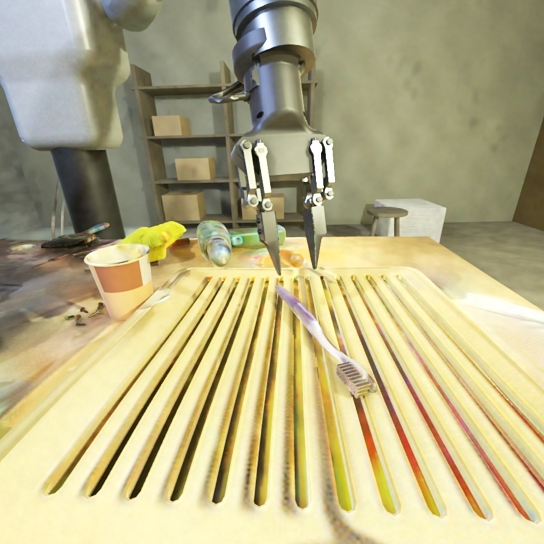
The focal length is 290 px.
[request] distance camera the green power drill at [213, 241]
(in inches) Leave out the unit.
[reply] 19.3
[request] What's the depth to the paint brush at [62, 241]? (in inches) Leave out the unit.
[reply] 24.2
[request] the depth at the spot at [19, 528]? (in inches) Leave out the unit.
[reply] 5.3
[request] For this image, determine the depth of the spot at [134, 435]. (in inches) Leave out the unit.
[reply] 7.0
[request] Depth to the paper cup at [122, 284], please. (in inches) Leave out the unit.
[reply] 13.7
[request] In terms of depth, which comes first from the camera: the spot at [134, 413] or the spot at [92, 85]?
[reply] spot at [134, 413]
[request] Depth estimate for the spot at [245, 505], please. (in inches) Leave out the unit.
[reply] 5.6
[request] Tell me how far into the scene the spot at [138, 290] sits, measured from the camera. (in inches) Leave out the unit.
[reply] 14.3
